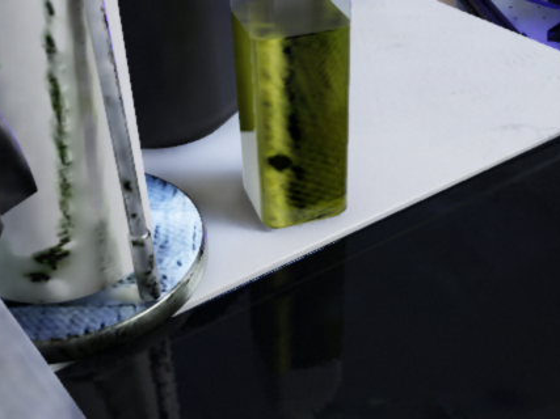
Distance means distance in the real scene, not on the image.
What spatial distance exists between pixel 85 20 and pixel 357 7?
0.471 m

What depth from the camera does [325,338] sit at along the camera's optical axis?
1.373 feet

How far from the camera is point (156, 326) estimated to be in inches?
16.85

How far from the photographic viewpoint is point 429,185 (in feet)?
1.742

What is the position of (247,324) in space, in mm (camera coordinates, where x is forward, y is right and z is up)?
(429, -18, -62)

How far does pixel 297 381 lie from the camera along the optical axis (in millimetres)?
395

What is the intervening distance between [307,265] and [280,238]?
0.031 m

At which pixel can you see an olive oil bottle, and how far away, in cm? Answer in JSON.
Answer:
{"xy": [314, 140], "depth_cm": 46.5}

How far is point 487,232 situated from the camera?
0.488 m

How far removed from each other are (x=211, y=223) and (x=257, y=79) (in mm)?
111

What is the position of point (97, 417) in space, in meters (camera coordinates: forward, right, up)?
(0.379, -0.087, -0.099)

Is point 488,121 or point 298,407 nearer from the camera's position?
point 298,407

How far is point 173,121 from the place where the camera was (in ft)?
1.848

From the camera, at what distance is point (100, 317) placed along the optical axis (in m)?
0.415

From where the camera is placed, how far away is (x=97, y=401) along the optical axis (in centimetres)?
38.7

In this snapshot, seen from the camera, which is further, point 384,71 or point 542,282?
point 384,71

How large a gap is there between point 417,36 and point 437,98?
4.73 inches

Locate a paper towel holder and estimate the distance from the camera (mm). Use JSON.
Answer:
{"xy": [80, 320], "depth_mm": 414}

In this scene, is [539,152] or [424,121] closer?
[539,152]
